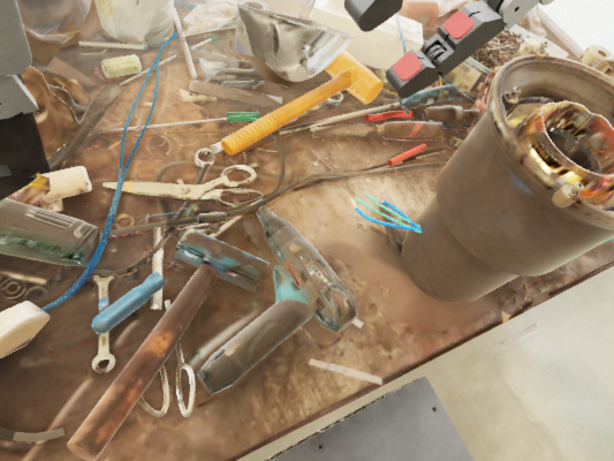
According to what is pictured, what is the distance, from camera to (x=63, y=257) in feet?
1.44

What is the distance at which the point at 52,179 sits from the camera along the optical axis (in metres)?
0.48

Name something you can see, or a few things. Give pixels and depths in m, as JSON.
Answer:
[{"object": "orange mallet", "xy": [362, 85], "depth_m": 0.694}, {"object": "hammer", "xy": [131, 388], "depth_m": 0.367}]

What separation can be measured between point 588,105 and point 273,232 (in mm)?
359

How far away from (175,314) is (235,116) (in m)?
0.32

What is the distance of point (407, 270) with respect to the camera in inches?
22.49

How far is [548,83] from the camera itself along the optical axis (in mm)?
430

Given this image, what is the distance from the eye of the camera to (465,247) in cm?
44.5

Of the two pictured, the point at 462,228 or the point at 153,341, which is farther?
the point at 462,228

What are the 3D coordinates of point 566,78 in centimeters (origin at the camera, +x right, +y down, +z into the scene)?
(26.0, -15.2, 43.3)

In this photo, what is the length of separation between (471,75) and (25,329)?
2.510 ft

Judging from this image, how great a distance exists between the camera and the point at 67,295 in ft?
1.43

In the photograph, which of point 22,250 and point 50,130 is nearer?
point 22,250

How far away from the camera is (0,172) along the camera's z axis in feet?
1.16

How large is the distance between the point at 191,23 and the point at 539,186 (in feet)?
1.96

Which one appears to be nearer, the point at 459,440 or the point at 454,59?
the point at 454,59

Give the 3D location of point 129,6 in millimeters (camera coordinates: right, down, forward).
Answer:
(-254, -320, 606)

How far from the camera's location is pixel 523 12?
50.7cm
